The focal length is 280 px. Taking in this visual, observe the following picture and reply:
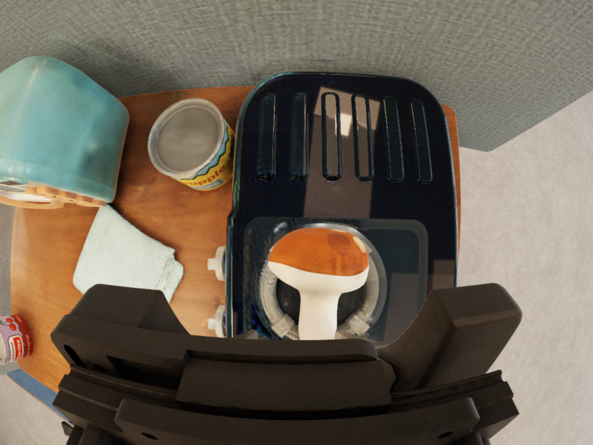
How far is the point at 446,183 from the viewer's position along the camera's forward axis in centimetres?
18.8

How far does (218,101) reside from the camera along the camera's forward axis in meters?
0.258

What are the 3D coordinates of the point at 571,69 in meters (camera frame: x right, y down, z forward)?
(0.239, -0.133, 0.130)

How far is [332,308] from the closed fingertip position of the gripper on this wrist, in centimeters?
2.6

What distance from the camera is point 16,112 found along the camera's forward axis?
11.6cm

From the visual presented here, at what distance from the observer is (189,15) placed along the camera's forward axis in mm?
161

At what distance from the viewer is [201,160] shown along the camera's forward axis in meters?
0.199

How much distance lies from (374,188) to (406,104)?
76 millimetres

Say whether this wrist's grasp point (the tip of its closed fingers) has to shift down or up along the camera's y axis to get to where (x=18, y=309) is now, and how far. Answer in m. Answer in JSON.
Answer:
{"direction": "down", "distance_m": 0.065}

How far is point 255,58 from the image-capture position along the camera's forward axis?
0.221 meters

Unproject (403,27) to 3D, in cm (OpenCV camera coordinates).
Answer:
(7.9, -14.3, 16.0)

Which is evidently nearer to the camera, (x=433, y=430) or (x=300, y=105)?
(x=433, y=430)

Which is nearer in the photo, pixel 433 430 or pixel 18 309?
pixel 433 430

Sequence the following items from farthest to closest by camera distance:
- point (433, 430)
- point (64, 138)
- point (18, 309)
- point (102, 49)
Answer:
point (18, 309) → point (102, 49) → point (64, 138) → point (433, 430)

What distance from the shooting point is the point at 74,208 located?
0.850 feet

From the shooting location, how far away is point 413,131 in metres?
0.191

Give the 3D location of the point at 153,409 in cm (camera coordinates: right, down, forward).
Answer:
(-1.8, 2.4, 2.7)

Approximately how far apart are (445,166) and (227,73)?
218 millimetres

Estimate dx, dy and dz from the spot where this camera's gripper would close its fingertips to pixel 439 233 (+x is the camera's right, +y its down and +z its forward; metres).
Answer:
(0.104, -0.058, 0.033)

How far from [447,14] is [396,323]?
22.3 cm

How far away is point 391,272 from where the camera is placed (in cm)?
18.6

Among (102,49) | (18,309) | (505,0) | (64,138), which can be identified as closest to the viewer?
(505,0)

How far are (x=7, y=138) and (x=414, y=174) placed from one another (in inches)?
11.77

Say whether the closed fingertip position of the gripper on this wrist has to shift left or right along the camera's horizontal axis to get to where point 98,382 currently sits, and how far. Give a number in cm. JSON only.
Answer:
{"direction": "left", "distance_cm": 3.5}

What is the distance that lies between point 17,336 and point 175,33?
1.392ft

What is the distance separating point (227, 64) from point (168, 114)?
0.078 m

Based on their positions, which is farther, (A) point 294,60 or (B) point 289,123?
(A) point 294,60
